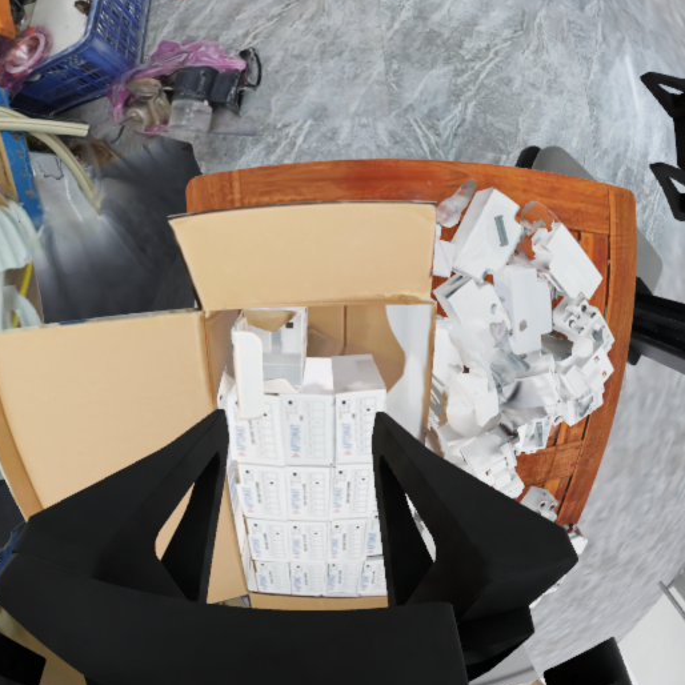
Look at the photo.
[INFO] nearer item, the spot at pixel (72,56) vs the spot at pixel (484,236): the spot at pixel (484,236)
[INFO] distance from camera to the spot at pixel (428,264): 0.195 m
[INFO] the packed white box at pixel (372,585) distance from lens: 0.284 m
